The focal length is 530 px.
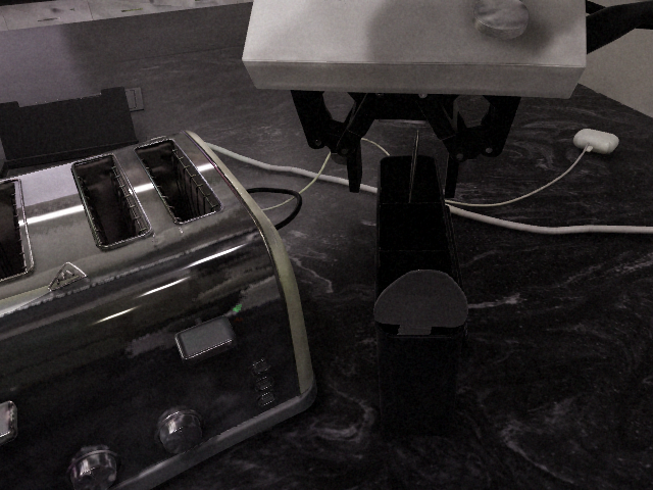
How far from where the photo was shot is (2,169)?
822mm

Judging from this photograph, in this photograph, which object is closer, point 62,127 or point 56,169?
point 56,169

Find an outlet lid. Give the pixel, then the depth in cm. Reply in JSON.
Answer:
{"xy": [55, 136], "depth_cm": 85.3}

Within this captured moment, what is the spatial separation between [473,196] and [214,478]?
0.468 m

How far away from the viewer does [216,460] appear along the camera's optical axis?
40.4 centimetres

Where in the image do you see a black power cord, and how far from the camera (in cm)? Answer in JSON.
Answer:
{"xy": [297, 207], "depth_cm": 63.8}

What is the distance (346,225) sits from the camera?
651 mm

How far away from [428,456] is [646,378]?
0.673 ft

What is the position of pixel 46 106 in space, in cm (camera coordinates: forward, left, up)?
(84.5, 44.1, 21.8)

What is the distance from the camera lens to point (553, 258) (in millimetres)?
576

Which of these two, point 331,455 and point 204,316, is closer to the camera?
point 204,316

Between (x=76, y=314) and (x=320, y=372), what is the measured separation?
22.3cm

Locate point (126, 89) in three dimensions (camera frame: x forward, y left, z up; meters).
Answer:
(1.082, 0.405, 0.315)

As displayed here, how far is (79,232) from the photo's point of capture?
0.353 m

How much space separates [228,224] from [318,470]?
194 mm

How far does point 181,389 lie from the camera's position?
13.84 inches

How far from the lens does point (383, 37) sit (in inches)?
8.16

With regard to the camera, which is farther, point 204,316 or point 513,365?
point 513,365

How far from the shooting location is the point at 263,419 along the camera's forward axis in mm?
405
